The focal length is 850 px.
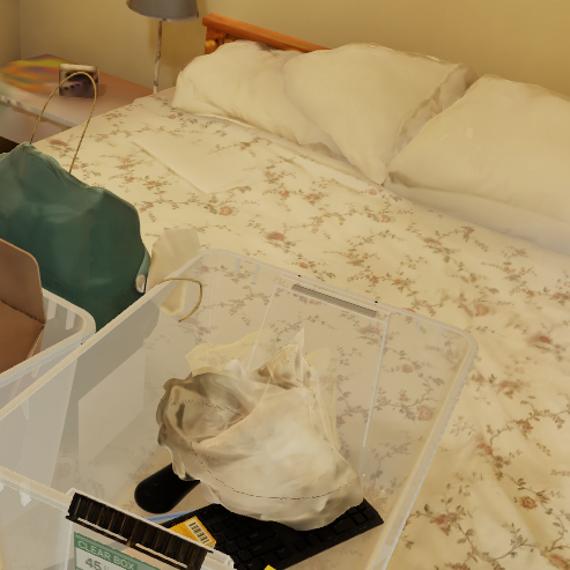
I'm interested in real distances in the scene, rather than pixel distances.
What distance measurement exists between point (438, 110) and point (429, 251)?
20.30 inches

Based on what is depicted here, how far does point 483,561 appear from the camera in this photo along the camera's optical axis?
1.045m

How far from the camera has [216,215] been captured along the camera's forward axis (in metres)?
1.742

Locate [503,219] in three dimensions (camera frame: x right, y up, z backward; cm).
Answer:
(45.1, 13.0, -184.6)

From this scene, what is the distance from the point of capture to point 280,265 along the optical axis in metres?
1.626

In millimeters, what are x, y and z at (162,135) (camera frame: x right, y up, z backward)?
(-290, 343, -2028)

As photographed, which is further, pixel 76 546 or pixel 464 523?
pixel 464 523

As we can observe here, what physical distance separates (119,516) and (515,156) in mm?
1407

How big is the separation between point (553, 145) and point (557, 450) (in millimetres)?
830

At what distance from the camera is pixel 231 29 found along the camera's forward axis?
2.401 meters

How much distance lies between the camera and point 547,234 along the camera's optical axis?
181.7 centimetres

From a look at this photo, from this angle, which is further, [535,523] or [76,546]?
[535,523]

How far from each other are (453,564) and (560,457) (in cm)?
29.0

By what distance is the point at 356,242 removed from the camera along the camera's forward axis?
1.743 metres

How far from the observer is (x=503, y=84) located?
2.002 m

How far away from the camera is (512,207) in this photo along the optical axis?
72.47 inches
